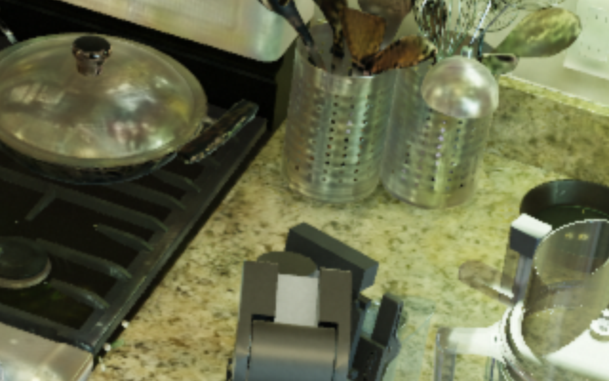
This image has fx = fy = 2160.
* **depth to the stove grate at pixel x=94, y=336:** 7.5 ft
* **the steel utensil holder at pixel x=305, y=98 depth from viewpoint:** 8.2 ft
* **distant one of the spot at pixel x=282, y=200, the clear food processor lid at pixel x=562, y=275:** the spot at pixel x=282, y=200
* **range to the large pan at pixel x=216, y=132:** 7.9 ft
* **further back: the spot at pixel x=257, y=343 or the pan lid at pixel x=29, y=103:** the pan lid at pixel x=29, y=103
